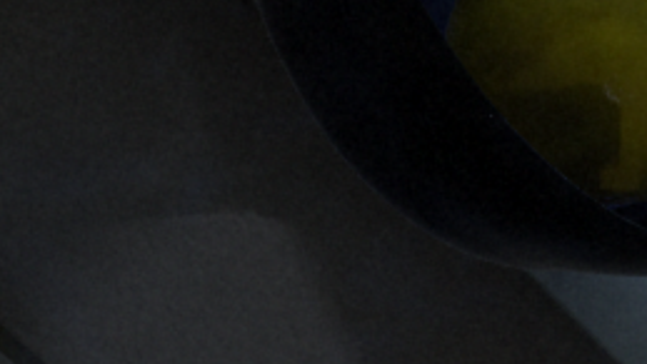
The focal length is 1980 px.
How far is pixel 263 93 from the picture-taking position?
21.30 inches

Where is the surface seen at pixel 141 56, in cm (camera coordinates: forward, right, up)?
(54.1, -5.0, 3.5)

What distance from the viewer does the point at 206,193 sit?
22.41 inches

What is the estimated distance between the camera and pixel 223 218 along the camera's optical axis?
1.883 feet

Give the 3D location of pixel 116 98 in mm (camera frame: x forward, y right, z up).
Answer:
(553, -58, 23)

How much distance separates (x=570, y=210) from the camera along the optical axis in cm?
44.6

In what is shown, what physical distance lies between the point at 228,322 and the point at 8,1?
0.412 feet

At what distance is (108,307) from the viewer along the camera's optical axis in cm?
60.8

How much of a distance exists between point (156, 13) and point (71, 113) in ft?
0.155

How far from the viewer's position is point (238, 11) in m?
0.500

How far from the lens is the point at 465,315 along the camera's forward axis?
1.900 feet

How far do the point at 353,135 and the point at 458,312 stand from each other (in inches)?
5.09

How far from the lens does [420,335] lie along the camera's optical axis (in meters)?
0.588

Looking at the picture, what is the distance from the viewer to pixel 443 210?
0.467 metres

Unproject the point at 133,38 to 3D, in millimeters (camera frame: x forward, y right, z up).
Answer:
(538, -52, 39)
